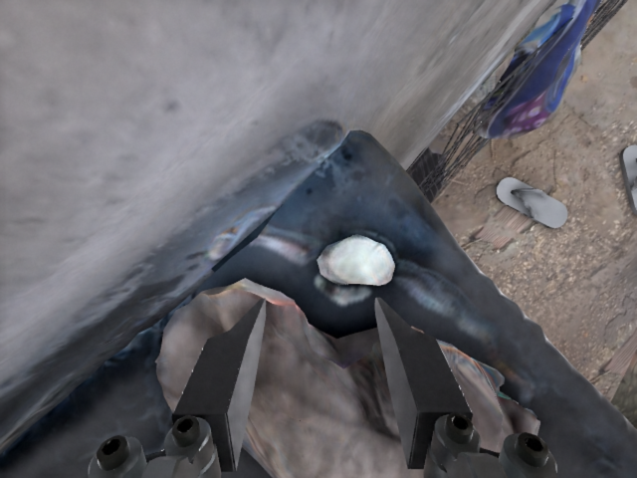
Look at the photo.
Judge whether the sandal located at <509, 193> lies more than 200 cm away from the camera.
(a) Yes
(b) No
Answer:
b
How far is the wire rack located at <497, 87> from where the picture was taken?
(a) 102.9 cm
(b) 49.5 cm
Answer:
b
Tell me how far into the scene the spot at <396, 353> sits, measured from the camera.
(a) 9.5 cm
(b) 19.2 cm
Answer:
a
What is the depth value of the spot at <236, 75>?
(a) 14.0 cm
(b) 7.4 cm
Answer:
b
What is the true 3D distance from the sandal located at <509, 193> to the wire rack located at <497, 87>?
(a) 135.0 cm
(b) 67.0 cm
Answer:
b
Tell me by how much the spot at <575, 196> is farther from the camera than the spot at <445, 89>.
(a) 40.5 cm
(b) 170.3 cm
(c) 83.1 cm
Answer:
c
